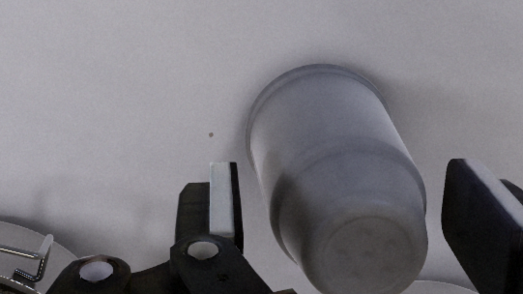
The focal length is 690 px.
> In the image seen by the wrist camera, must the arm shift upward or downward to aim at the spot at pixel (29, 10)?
up
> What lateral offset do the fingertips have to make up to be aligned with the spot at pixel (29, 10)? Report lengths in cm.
8.3 cm left
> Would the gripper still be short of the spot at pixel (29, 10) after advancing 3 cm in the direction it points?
yes
